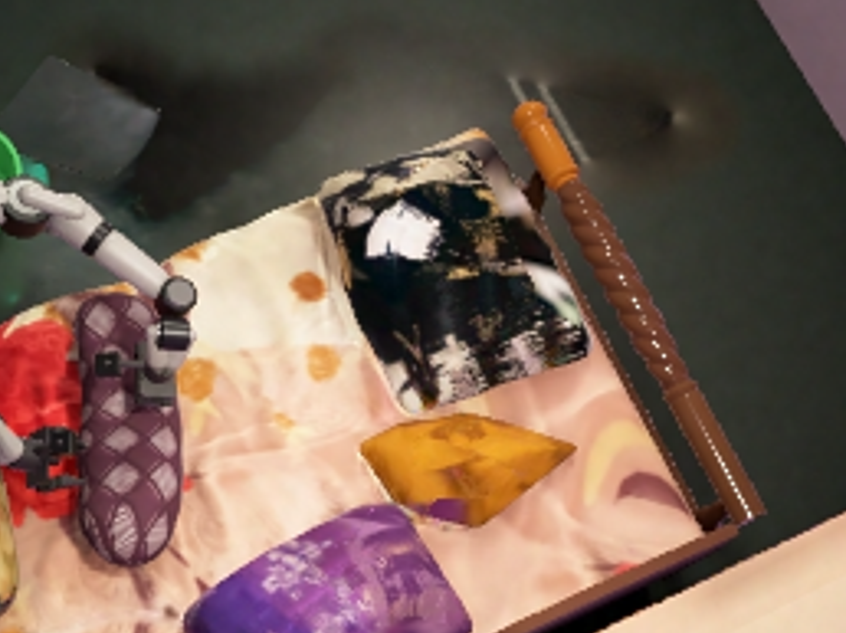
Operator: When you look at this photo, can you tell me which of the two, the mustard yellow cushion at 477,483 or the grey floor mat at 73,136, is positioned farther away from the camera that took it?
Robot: the grey floor mat
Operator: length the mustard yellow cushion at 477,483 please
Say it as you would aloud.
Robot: one foot
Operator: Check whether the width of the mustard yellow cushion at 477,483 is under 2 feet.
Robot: yes
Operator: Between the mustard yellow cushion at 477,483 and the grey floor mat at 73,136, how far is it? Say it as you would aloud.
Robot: five feet
